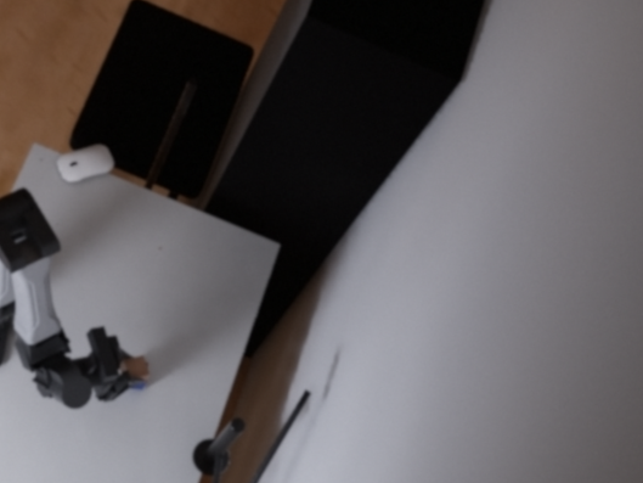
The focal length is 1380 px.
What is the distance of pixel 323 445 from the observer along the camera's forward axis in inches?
85.53

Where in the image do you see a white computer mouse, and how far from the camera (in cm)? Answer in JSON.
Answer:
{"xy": [73, 167], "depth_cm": 265.6}

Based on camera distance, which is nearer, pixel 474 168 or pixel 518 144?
pixel 518 144

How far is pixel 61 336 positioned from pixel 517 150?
0.923 meters

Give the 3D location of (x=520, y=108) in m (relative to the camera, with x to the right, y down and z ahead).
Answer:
(0.262, -0.174, 1.831)

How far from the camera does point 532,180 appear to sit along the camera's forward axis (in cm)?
163.6

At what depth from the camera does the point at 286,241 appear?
2.861 m

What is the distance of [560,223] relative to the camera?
1467 mm

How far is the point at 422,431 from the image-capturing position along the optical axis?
1658mm

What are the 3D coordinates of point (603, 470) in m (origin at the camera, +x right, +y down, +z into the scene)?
(0.224, 0.181, 1.103)

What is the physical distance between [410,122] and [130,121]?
0.844 m

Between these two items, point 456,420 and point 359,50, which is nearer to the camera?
point 456,420

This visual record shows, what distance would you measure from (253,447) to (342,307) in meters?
0.488

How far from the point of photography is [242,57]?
316.7 cm

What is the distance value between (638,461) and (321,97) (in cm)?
143.5

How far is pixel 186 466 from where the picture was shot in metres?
2.494

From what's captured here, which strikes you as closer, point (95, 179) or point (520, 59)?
point (520, 59)

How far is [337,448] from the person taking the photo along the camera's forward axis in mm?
2072
